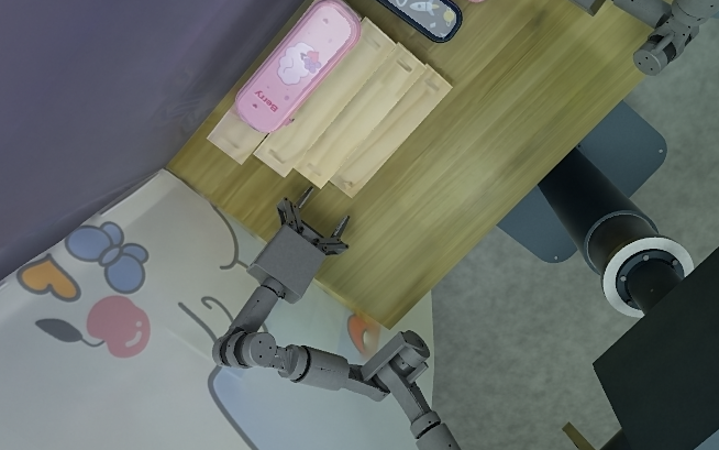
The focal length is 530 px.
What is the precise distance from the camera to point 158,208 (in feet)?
3.389

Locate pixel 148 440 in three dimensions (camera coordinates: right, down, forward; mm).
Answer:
(-274, 283, 777)

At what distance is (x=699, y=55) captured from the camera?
1582 mm

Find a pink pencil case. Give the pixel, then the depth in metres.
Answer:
(273, 79), 0.744 metres

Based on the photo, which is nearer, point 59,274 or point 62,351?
point 62,351

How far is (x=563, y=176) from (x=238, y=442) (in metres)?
0.899

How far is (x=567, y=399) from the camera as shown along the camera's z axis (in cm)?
218.6

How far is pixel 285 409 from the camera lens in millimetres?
953

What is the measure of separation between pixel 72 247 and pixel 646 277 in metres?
0.906

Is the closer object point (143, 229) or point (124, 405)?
point (124, 405)

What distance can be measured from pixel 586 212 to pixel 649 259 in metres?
0.205

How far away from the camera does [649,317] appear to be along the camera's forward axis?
74.4 cm

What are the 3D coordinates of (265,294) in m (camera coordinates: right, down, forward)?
(-0.144, 0.107, 0.882)

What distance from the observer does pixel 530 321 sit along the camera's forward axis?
6.727ft

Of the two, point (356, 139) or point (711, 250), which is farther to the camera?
point (711, 250)

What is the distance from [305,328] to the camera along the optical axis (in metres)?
1.110

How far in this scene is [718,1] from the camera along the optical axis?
0.566 meters

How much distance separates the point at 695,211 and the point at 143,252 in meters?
1.792
